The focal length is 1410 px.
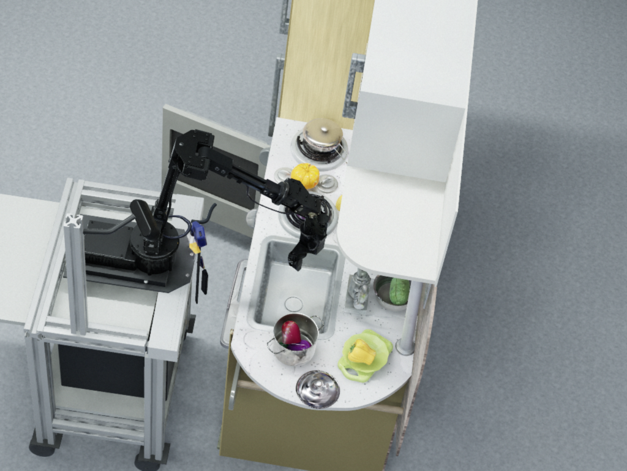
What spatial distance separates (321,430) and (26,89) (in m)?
1.457

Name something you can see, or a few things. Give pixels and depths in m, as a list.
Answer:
- silver pot lid (326, 393): 2.877 m
- green cutting board (361, 375): 2.913 m
- steel lid (327, 129): 3.237 m
- red toy produce (292, 335): 2.917 m
- yellow bell pepper (363, 351): 2.893 m

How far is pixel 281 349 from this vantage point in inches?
113.50

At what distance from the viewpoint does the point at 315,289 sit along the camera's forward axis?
3.131 metres

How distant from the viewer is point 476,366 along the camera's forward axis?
3616mm

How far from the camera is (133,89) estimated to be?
408.5cm

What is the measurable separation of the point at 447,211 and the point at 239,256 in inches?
44.85

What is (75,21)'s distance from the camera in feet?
13.886

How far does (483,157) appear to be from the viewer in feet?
13.304

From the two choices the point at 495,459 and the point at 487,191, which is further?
the point at 487,191

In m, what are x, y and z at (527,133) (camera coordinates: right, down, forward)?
(0.627, -0.299, 4.131)

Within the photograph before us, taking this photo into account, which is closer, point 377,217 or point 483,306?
point 377,217

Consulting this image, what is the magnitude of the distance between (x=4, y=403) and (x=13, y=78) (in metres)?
1.084

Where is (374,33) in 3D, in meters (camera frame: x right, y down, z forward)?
(0.122, -0.403, 2.814)

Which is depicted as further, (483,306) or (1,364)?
(483,306)

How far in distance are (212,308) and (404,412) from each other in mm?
838

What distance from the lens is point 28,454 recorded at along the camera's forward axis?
3.341 m

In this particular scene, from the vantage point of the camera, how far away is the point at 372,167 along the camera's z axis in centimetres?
288.3
